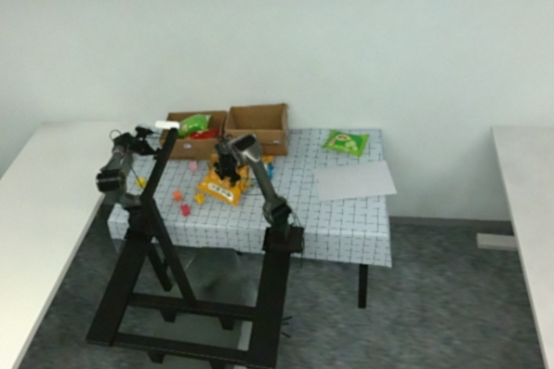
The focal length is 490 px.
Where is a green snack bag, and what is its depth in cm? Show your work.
Location: (356, 144)
Edge pixels: (329, 137), (365, 146)
Span in the image = sqrt((365 - 329)^2 + (146 - 137)^2) = 37 px
Physical span ≈ 17.6 cm
Depth = focal length * physical span / span in the image = 490 * 17.6 / 37 = 233.1 cm
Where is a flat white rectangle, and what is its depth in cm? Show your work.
Location: (352, 178)
Edge pixels: (316, 185), (391, 176)
Span in the image = sqrt((391 - 316)^2 + (185 - 176)^2) = 76 px
Physical span ≈ 33.1 cm
Depth = focal length * physical span / span in the image = 490 * 33.1 / 76 = 213.4 cm
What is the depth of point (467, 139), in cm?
233.6
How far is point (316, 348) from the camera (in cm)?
239.6
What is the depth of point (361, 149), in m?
2.245
